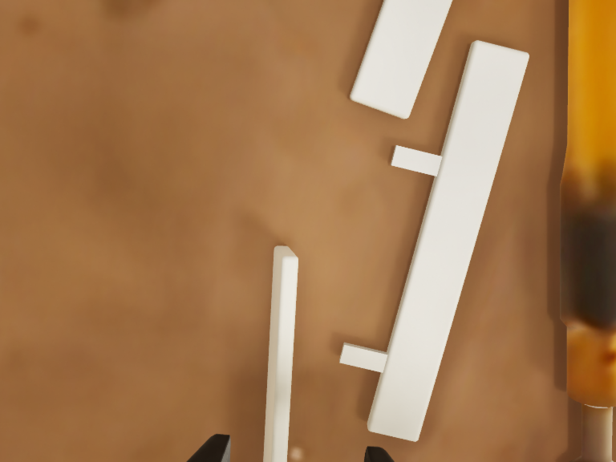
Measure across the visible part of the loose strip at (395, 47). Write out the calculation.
Physical span ≈ 1.3 cm
Edge pixels: (369, 38), (429, 60)
Span in the image = √((429 − 369)² + (60 − 38)²) = 64 px
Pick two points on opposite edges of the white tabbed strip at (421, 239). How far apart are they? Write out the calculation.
Physical span ≈ 8.5 cm
Edge pixels: (367, 428), (479, 41)
Span in the image = √((479 − 367)² + (428 − 41)²) = 403 px
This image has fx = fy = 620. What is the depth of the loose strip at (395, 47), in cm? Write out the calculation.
Depth = focal length × physical span / span in the image = 620 × 1.3 / 64 = 12.6 cm
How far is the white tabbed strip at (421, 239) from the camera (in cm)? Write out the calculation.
Depth = focal length × physical span / span in the image = 620 × 8.5 / 403 = 13.1 cm
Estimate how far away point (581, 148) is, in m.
0.12
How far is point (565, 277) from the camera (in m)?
0.13
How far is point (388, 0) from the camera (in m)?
0.12
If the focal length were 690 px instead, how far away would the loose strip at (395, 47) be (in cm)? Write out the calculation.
Depth = focal length × physical span / span in the image = 690 × 1.3 / 64 = 14.0 cm
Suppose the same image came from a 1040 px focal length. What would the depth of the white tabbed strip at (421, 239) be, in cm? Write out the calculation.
Depth = focal length × physical span / span in the image = 1040 × 8.5 / 403 = 21.9 cm
